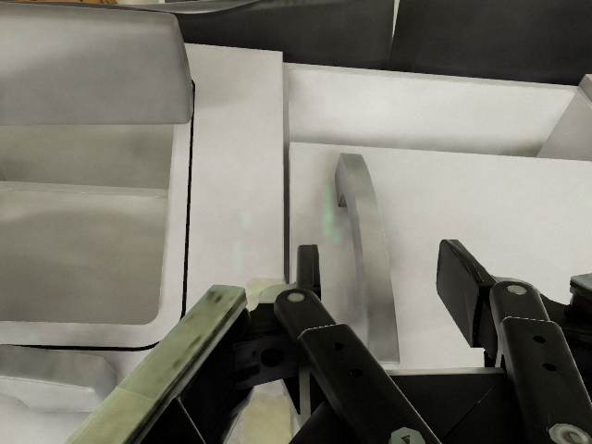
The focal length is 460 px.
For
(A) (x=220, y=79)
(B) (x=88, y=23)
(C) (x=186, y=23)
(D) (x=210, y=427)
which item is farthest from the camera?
(C) (x=186, y=23)

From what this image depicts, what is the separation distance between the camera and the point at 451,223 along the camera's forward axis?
245mm

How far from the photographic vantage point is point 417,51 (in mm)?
427

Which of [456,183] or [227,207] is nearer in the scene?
[227,207]

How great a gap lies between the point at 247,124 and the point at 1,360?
18.6cm

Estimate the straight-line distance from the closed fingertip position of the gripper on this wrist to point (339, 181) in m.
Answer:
0.082

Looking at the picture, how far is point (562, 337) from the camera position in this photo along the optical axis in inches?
3.78

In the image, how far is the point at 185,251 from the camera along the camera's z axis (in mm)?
215

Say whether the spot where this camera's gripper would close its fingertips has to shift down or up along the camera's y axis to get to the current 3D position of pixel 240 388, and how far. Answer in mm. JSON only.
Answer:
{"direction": "down", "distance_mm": 28}

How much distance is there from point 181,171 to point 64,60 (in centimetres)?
7.7

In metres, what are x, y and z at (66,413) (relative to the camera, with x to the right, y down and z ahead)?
(-0.081, 0.068, 0.162)

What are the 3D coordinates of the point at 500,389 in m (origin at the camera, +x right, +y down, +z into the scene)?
(0.041, 0.034, 0.092)

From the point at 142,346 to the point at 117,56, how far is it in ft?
0.401

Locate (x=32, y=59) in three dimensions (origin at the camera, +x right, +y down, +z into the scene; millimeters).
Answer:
(-114, -70, 198)

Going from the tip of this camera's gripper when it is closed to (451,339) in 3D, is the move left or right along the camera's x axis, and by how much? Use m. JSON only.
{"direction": "right", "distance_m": 0.037}

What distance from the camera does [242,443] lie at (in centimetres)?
16.1

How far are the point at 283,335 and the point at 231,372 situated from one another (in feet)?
0.053

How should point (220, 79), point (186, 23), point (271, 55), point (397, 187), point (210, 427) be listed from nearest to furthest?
point (210, 427) → point (397, 187) → point (220, 79) → point (271, 55) → point (186, 23)

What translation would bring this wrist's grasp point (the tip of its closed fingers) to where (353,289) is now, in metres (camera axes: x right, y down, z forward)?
(-0.003, 0.016, 0.038)

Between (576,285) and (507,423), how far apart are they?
0.180 ft

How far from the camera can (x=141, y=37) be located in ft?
0.624

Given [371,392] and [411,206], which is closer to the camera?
[371,392]

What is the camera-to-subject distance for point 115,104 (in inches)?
8.45

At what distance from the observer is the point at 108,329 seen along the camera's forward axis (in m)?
0.185

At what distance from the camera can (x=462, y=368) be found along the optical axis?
0.326 feet

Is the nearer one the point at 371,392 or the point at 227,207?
the point at 371,392

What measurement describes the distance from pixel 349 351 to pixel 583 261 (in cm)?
19.7
